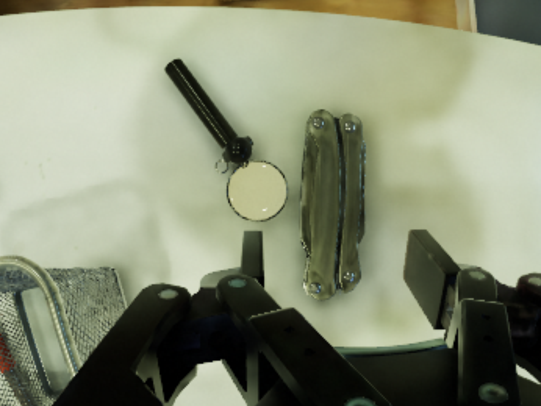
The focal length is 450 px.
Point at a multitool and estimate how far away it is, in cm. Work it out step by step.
Pixel: (336, 194)
Edge pixels: (324, 109), (336, 307)
Size in the image = √((336 − 324)² + (307 − 109)²) = 198 px
Physical size ≈ 10.3 cm
Depth = focal length × physical size ÷ size in the image = 450 × 10.3 ÷ 198 = 23.4 cm
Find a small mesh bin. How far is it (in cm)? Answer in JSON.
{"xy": [47, 322], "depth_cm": 23.3}
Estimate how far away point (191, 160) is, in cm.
24.3
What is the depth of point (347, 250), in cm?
22.9
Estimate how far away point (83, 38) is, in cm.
24.2
